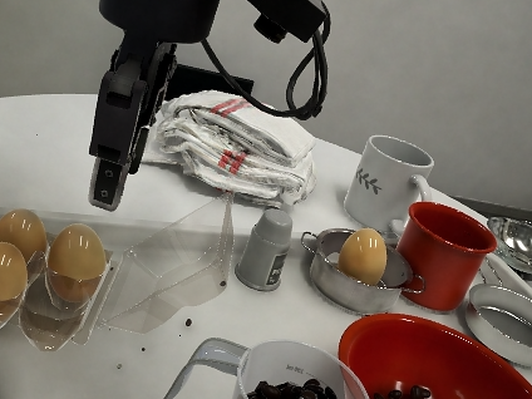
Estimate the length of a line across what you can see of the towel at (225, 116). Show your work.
Physical size ≈ 18.8 cm
Opposite edges: (179, 97), (309, 151)
Apparent size = √((309 − 179)² + (151 − 97)²) = 141 px
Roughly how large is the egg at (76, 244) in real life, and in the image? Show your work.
Physical size ≈ 4.3 cm
Opposite edges: (76, 223), (76, 279)
Apparent size = 279 − 223 = 56 px
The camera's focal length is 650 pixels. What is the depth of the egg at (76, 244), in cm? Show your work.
Depth = focal length × physical size ÷ apparent size = 650 × 4.3 ÷ 56 = 49.9 cm
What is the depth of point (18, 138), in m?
0.770
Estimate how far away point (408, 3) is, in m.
1.200
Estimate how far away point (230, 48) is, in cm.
119.7
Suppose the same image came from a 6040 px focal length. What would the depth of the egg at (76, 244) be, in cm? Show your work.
Depth = focal length × physical size ÷ apparent size = 6040 × 4.3 ÷ 56 = 463.8 cm
